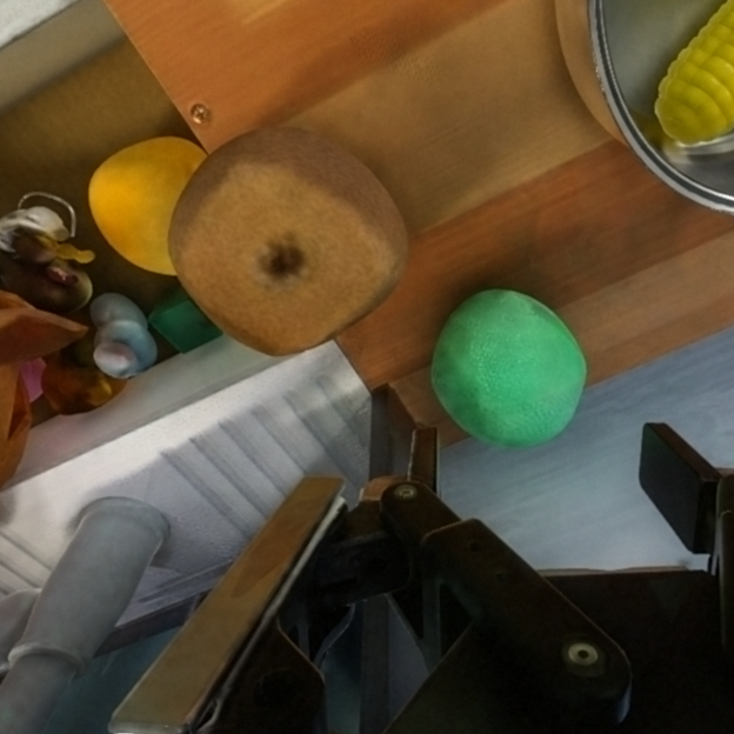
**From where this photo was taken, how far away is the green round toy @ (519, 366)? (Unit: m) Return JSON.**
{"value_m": 0.187}

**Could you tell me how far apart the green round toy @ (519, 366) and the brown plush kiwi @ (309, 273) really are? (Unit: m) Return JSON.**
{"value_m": 0.082}

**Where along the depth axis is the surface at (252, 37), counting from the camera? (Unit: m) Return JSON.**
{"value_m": 0.187}

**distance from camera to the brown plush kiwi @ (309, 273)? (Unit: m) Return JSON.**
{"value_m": 0.171}

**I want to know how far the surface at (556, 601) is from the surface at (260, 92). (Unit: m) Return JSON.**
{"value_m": 0.192}

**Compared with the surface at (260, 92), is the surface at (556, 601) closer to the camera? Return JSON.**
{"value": true}

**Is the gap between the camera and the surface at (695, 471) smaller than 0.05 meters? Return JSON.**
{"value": false}

